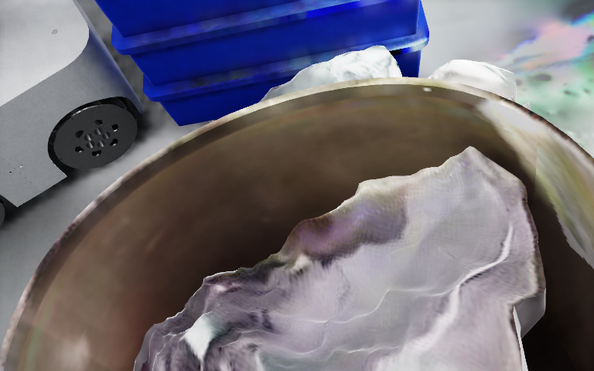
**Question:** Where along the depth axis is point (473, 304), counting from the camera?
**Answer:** Around 51.7 centimetres.

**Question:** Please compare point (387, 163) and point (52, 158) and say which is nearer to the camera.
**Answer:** Point (387, 163).

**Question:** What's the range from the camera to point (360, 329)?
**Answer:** Around 58.4 centimetres.

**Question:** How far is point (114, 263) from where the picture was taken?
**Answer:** Around 67.8 centimetres.

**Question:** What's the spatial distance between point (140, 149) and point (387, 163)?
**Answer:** Around 84.5 centimetres.

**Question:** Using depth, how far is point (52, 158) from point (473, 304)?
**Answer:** Around 123.6 centimetres.

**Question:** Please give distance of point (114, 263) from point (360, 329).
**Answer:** Around 28.4 centimetres.

